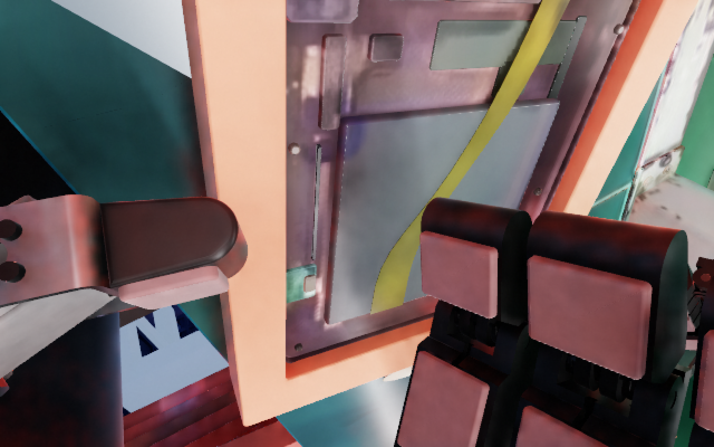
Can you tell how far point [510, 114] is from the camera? I'd say 19.6 cm.
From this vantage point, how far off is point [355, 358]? Roughly 24.7 cm.
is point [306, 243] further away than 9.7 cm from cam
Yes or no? yes
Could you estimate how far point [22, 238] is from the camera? The depth is 8.2 cm.
